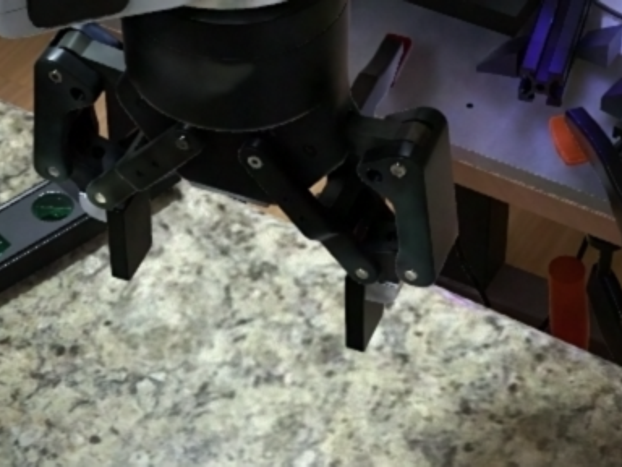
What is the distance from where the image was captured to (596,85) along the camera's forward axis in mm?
1242

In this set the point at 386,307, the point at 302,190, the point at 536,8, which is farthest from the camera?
the point at 536,8

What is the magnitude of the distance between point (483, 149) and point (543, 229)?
1.129m

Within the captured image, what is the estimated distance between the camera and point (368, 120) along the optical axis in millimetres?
720

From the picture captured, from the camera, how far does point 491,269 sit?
210.9 cm

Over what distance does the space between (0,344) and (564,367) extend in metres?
0.275

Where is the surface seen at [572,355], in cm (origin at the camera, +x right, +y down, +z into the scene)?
(12.7, 5.9, 105.5)

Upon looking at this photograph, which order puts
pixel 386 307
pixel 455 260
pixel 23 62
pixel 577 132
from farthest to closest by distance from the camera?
pixel 23 62, pixel 455 260, pixel 577 132, pixel 386 307

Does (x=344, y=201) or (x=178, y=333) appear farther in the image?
(x=178, y=333)

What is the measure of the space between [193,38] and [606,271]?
23.54 inches

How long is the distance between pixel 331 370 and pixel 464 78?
0.263 meters

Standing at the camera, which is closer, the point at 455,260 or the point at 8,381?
the point at 8,381

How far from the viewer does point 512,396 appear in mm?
1037

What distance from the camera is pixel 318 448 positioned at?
101.6 cm

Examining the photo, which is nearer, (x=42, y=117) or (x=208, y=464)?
(x=42, y=117)

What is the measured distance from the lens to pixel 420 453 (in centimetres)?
101.3

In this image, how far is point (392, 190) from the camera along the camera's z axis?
2.342 feet

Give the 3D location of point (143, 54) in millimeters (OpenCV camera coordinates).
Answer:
(-53, -56, 687)

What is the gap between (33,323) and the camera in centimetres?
107.5

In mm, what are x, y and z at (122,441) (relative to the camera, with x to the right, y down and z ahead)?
(-88, 98, 1021)

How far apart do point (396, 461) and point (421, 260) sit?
0.967 feet

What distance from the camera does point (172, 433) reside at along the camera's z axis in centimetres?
102.4

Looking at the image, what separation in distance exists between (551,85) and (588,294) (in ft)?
0.400
